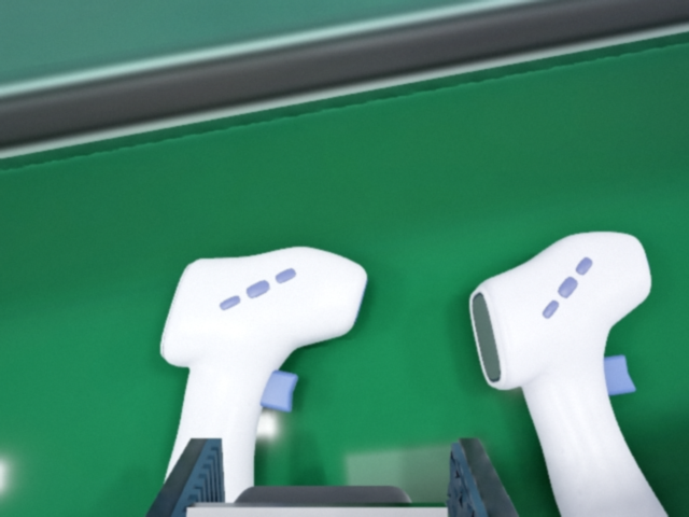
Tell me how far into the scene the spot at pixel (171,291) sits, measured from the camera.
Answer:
~26.9 cm.
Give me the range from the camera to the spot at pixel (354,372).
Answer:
~25.6 cm.
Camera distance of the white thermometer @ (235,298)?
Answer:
~22.9 cm.
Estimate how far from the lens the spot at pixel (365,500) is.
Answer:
~6.2 cm.
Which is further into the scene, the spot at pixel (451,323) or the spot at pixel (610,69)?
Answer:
The spot at pixel (610,69).
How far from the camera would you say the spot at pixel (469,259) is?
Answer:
~27.4 cm.
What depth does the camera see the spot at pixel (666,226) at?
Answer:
~28.0 cm.
